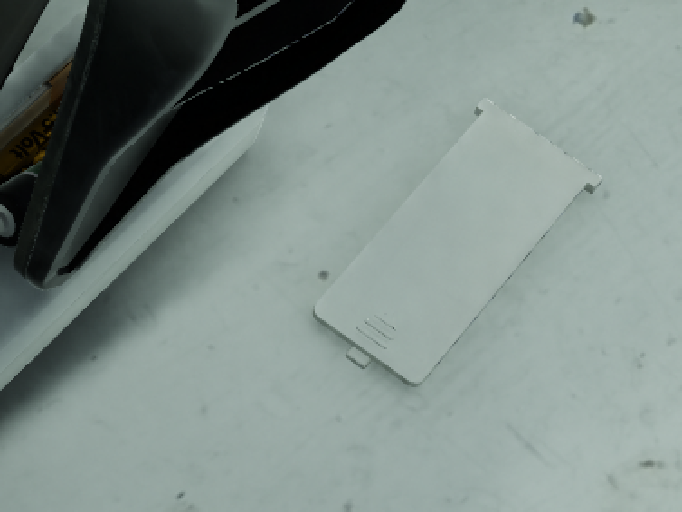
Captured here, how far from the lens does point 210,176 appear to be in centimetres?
54.3

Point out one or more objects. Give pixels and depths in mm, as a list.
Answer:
- battery cover [451,279]: 549 mm

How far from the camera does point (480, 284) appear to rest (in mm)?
550

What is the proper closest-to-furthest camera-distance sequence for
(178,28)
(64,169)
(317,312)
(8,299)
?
(178,28), (64,169), (8,299), (317,312)

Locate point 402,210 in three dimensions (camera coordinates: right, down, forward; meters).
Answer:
(0.011, -0.008, 0.555)

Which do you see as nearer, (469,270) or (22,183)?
(22,183)

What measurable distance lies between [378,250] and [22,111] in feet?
0.23

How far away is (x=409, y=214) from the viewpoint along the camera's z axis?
555 millimetres

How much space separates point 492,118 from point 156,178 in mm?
99

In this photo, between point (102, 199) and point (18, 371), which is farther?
point (18, 371)

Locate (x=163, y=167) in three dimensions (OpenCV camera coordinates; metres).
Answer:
(-0.029, -0.014, 0.490)

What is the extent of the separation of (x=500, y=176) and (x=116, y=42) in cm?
14.3

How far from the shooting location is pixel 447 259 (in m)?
0.55

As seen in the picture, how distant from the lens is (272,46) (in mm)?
462

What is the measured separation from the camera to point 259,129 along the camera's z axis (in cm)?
55.2

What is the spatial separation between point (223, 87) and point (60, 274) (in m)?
0.04

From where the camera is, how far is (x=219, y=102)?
0.49 m

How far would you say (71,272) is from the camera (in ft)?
1.62
